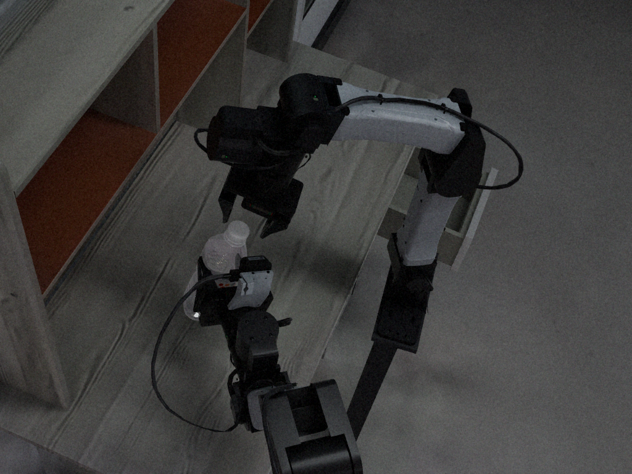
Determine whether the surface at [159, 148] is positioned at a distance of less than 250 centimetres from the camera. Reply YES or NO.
YES
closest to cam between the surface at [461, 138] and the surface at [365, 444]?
The surface at [461, 138]
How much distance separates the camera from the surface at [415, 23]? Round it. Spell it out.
Three hundred five centimetres
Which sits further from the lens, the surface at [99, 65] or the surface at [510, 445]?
The surface at [510, 445]
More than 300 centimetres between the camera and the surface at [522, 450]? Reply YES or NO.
NO
